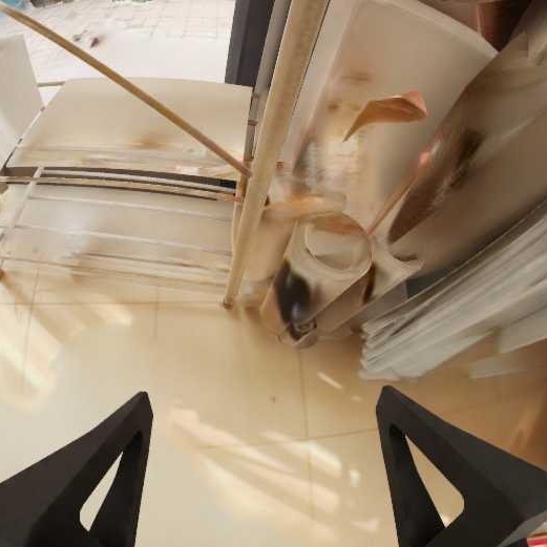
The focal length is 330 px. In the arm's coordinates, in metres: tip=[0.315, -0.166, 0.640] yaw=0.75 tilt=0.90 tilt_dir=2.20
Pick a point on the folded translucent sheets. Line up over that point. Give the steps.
Folded translucent sheets: pixel (517, 280)
Going straight down, the gripper lands at: (210, 422)
Gap right in the picture ≈ 0.318 m
Gap up in the picture ≈ 0.122 m
Picture right, in the arm's axes = (cos(yaw), sin(yaw)) = (cos(0.75), sin(0.75)) = (0.732, 0.682)
Picture up, in the arm's axes = (-sin(yaw), cos(yaw)) = (-0.682, 0.732)
Move = gap right × picture right + gap up × picture up = 0.318 × (0.732, 0.682) + 0.122 × (-0.682, 0.732) = (0.150, 0.306) m
Target = tip + move = (0.315, -0.166) + (0.150, 0.306) = (0.465, 0.140) m
Length of the move = √(0.150² + 0.306²) = 0.341 m
Already lined up (within 0.02 m)? 0.341 ≥ 0.02, so no
